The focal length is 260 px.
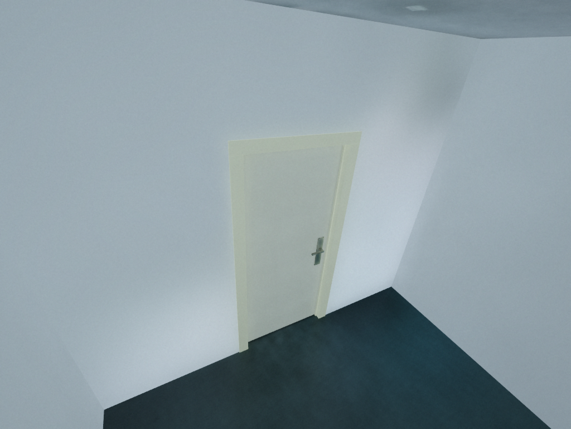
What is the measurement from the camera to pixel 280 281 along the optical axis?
101.71 inches

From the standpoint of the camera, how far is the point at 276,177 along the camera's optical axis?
1.983 m

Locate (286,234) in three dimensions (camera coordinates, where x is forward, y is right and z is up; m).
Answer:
(2.314, 0.007, -0.175)

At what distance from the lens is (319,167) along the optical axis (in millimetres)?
2127

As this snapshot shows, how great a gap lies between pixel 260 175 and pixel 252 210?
284 millimetres

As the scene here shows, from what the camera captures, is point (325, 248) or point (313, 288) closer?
point (325, 248)

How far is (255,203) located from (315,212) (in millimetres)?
616

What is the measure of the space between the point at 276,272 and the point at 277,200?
0.770m

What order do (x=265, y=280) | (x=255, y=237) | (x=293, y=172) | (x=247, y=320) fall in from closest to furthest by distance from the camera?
(x=293, y=172), (x=255, y=237), (x=265, y=280), (x=247, y=320)

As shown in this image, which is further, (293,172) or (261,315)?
(261,315)

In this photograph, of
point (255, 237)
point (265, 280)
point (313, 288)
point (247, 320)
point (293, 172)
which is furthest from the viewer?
point (313, 288)

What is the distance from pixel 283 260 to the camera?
8.069 ft

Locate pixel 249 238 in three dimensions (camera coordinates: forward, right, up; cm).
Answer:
(214.4, -29.4, -19.9)

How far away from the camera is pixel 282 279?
2583mm

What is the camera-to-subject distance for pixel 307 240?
8.141 ft

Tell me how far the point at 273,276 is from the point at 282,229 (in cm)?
51.8

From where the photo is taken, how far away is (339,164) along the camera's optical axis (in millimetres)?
2213

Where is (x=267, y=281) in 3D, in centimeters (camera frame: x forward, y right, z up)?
(249.2, -17.2, -63.4)

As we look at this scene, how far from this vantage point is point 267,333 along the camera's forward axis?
290.0cm

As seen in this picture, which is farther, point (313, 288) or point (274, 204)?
point (313, 288)

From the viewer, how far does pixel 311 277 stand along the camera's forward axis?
9.161 ft

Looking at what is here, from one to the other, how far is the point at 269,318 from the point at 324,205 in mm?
1355

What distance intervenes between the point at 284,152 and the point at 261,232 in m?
0.685
